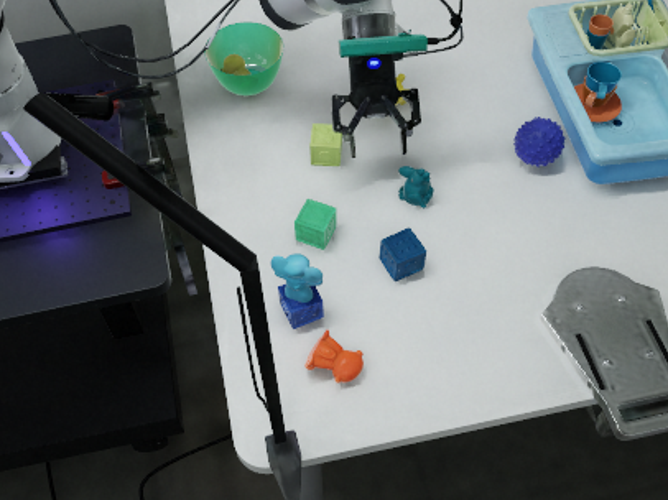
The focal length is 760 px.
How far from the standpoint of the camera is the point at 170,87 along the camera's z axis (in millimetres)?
2049

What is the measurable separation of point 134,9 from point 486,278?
3.663ft

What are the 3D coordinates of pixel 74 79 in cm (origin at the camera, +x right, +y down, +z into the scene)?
(-47.0, -30.8, 136.9)

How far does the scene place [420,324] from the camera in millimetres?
1208

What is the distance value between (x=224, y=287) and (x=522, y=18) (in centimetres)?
87.4

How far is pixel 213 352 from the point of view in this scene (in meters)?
1.909

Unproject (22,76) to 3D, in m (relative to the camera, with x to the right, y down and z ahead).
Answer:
(-0.461, -0.256, 1.113)

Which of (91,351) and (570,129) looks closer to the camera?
(570,129)

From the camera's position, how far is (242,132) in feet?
4.742

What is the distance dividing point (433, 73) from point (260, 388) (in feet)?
2.453

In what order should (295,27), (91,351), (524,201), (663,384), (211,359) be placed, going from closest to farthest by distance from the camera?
(663,384) < (295,27) < (524,201) < (91,351) < (211,359)

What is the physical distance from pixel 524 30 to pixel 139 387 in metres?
1.113

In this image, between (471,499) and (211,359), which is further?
(211,359)

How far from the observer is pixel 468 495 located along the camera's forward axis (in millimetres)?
1704

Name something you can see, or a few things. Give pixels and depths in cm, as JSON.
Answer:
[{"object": "green bowl", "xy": [247, 40], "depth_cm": 151.8}, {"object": "blue toy sink", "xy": [667, 109], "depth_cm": 139.7}, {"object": "teal toy animal", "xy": [418, 178], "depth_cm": 130.0}, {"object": "dark blue cube", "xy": [394, 255], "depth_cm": 121.7}]

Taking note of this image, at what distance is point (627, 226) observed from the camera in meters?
1.314

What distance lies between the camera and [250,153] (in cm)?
141.4

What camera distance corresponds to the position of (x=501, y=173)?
1382 mm
